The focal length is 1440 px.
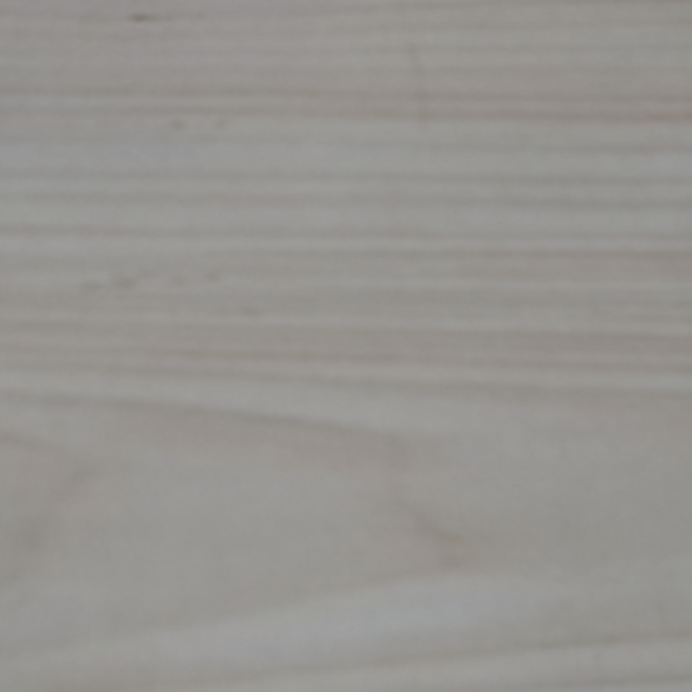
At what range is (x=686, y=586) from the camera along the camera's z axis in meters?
0.20

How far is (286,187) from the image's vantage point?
9.13 inches

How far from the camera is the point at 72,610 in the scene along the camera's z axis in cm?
18.7

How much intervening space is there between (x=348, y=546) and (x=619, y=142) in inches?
3.49

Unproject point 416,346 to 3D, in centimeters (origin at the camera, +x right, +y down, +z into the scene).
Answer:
(1.0, 0.0, 21.7)

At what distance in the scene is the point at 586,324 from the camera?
0.727ft

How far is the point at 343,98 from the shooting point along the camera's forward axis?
0.801 ft

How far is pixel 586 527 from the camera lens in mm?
202

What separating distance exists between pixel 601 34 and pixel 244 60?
0.206 ft

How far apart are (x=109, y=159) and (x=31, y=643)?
0.277 feet

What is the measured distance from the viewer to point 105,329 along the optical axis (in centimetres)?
21.3

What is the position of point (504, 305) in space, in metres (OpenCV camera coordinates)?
(0.024, -0.006, 0.222)

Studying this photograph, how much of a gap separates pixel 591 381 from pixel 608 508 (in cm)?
2.1

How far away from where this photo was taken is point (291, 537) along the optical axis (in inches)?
7.74

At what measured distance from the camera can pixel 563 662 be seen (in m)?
0.19

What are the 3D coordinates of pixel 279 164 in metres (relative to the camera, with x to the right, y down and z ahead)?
(-0.011, -0.030, 0.235)
